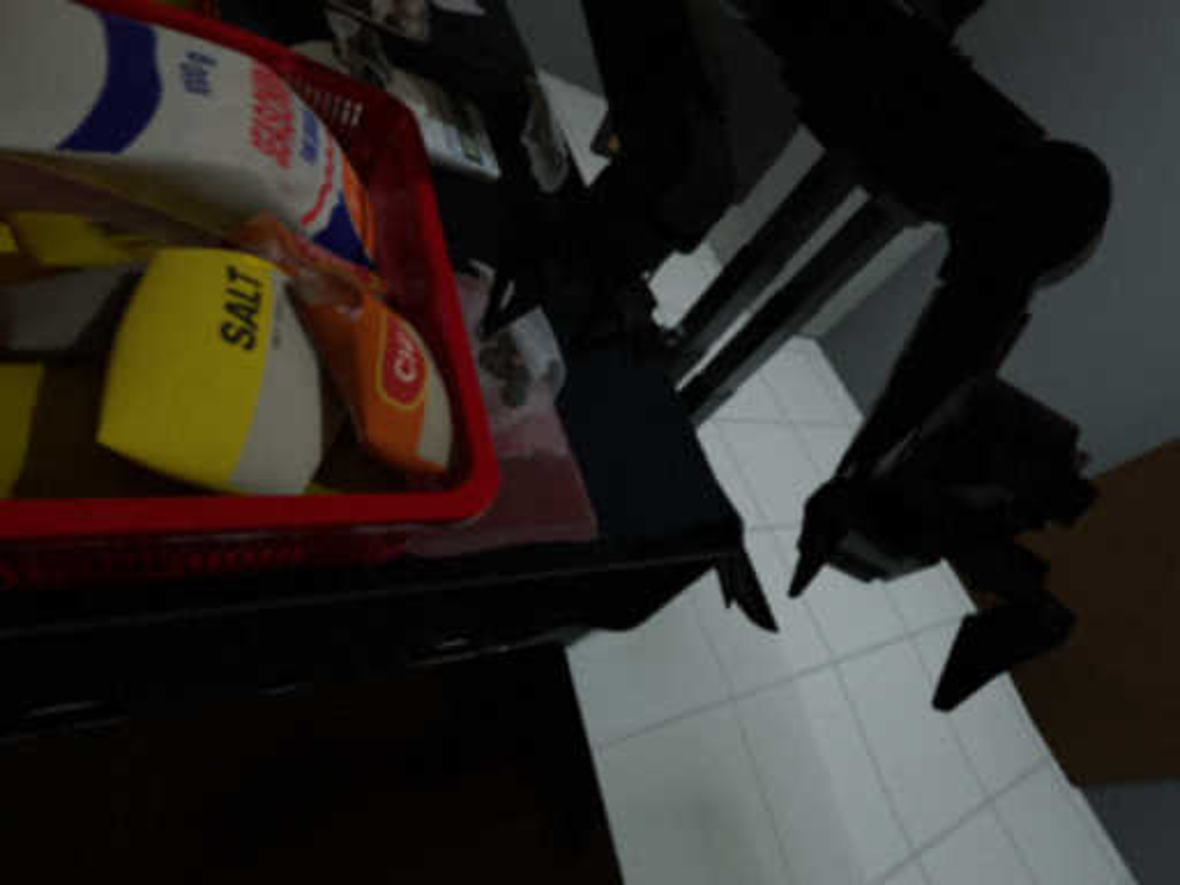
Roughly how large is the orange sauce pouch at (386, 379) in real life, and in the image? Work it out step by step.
True span ≈ 12.9 cm
Edges: (336, 274), (432, 474)
Span in pixels = √((432 − 336)² + (474 − 274)²) = 222 px
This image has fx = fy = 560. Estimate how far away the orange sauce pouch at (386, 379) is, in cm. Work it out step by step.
Distance from the camera = focal length × true span / span in pixels = 560 × 12.9 / 222 = 32.5 cm
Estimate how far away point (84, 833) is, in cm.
31.2
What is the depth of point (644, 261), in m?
0.405
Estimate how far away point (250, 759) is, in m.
0.364
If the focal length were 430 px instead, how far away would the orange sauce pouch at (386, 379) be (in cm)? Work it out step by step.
Distance from the camera = focal length × true span / span in pixels = 430 × 12.9 / 222 = 25.0 cm
